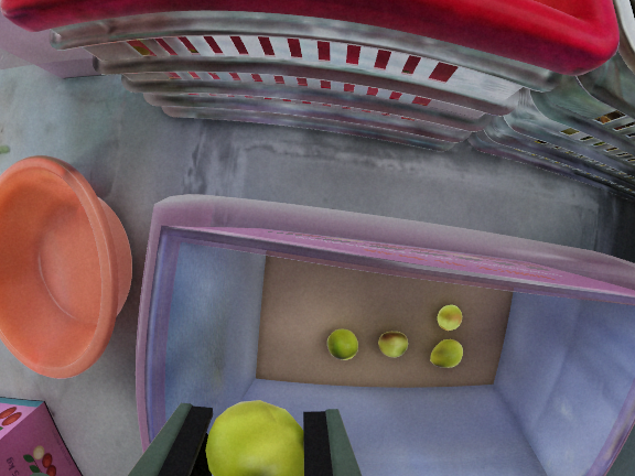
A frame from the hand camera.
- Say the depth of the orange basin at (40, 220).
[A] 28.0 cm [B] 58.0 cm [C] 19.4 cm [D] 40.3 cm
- [D]
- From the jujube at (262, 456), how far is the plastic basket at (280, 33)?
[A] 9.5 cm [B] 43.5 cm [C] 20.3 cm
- [C]
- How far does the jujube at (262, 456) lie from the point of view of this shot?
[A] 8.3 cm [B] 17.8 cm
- [A]
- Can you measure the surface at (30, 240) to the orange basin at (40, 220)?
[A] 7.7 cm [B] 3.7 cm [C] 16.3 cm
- [B]
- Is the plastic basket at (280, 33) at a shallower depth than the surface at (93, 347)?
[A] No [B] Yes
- [B]
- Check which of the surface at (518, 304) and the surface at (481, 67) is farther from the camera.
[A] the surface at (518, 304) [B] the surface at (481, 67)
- [A]
